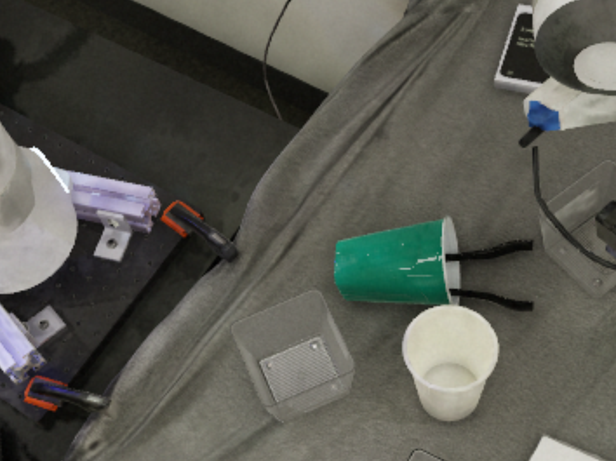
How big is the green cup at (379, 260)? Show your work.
Real size ≈ 12.1 cm
Edges: (334, 260), (445, 260)
Size in the image = 445 − 334 = 111 px
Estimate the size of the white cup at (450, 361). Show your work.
Real size ≈ 8.5 cm
Edges: (412, 377), (497, 343)
Size in the image = √((497 − 412)² + (377 − 343)²) = 92 px
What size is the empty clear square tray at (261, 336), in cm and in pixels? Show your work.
Real size ≈ 11.8 cm
Edges: (274, 304), (318, 408)
Size in the image = √((318 − 274)² + (408 − 304)²) = 113 px
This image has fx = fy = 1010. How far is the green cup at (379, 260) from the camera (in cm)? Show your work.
Distance from the camera = focal length × real size / size in the image = 1010 × 12.1 / 111 = 110.1 cm
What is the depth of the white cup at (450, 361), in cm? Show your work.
Distance from the camera = focal length × real size / size in the image = 1010 × 8.5 / 92 = 93.3 cm
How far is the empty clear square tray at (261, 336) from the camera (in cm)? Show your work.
Distance from the camera = focal length × real size / size in the image = 1010 × 11.8 / 113 = 105.5 cm
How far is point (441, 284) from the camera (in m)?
1.019
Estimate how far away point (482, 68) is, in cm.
122.0
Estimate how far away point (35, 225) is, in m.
1.064
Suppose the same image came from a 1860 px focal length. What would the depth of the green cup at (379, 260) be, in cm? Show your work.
Distance from the camera = focal length × real size / size in the image = 1860 × 12.1 / 111 = 202.8 cm
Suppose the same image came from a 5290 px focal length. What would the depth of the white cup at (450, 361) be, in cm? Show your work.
Distance from the camera = focal length × real size / size in the image = 5290 × 8.5 / 92 = 488.8 cm
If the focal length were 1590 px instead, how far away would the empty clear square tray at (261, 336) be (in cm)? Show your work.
Distance from the camera = focal length × real size / size in the image = 1590 × 11.8 / 113 = 166.0 cm
